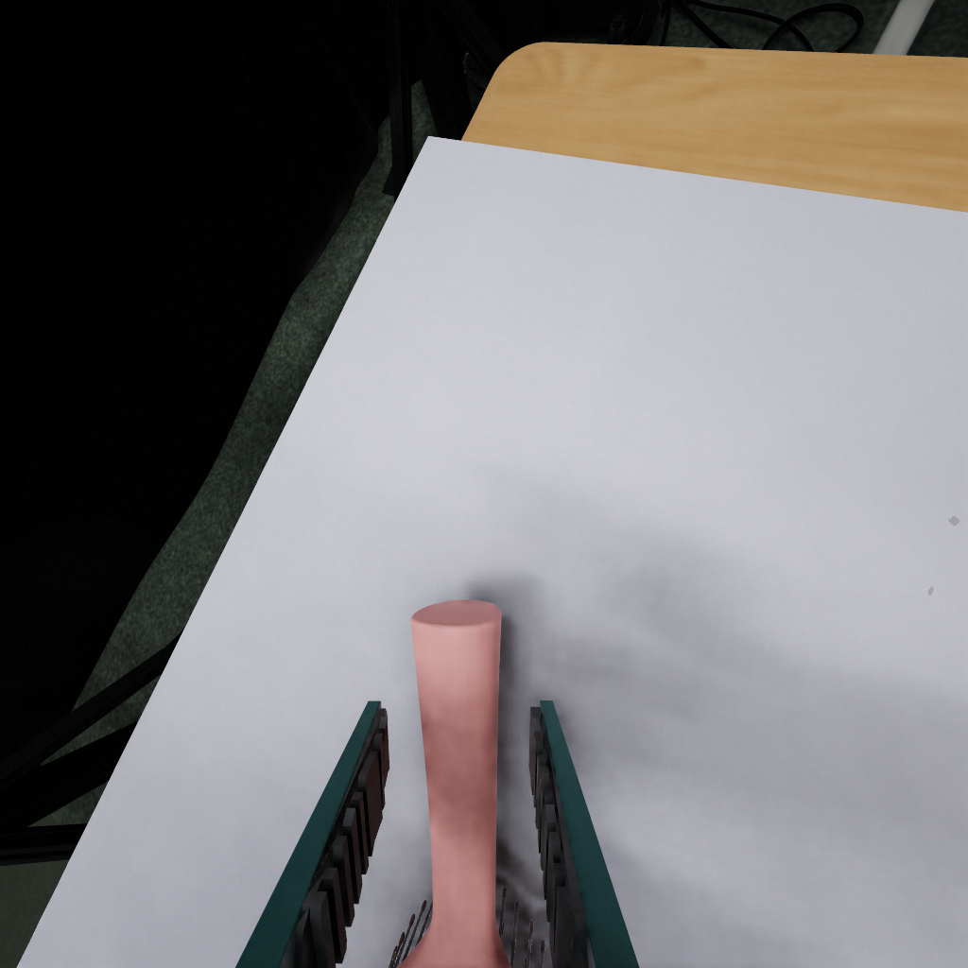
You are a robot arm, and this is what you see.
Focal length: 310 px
(1) How far should the hand move laterally to line up with the spot at (957, 355)? No need to be exact.
Solution: Right 17 cm.
(2) left or right of the gripper, the spot at (576, 701)?
Solution: Right.
(3) How far past the fingertips, in the pointing direction, is the spot at (957, 355)? No need to be exact.
Solution: 3 cm.
(4) Test item: indicate whether the spot at (541, 177) is located left or right of the gripper.
Solution: Right.
(5) In the tool frame, what's the up-or-down component of the offset to the spot at (541, 177) from the tool axis? No need to be exact.
Solution: Up 22 cm.
(6) if the hand moves 3.9 cm straight ahead, does it still fall short of the spot at (541, 177)
Solution: Yes.
